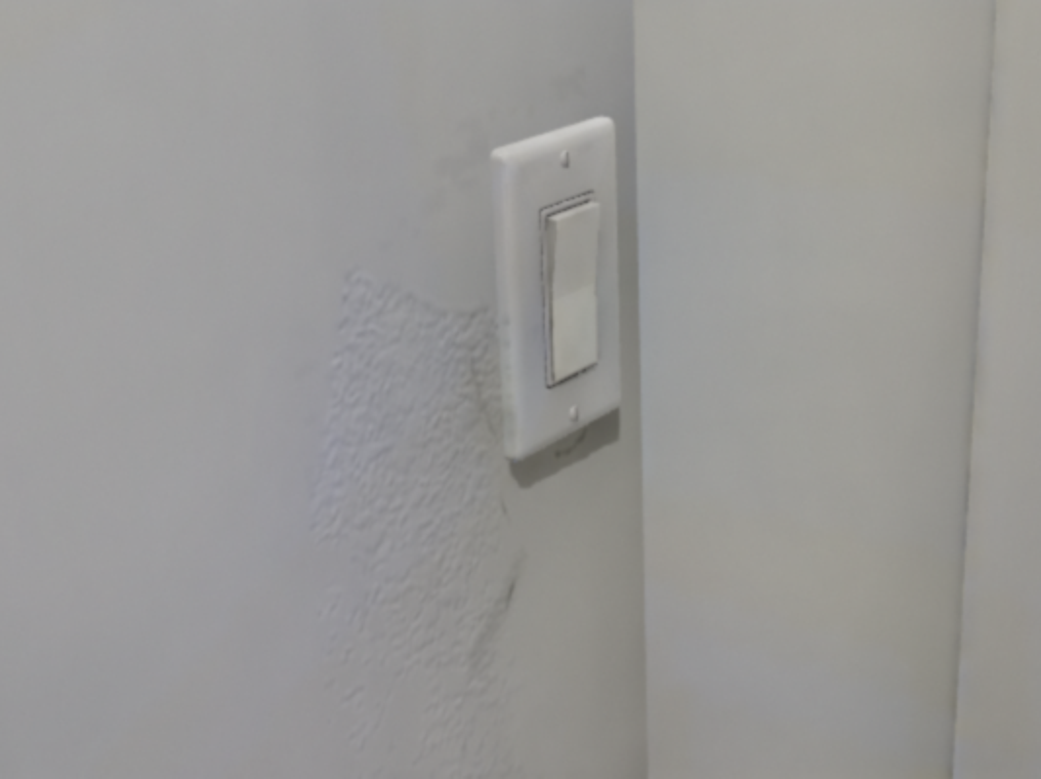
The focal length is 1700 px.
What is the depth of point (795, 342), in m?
0.630
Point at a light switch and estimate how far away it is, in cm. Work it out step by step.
Position in the image: (581, 332)
Endpoints: (573, 207), (573, 372)
Span in pixels = 372 - 207 = 165 px
Actual span ≈ 6.2 cm
Distance from the camera = focal length * actual span / span in pixels = 1700 * 6.2 / 165 = 63.9 cm
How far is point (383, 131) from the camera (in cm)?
52.4
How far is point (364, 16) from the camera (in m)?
0.508
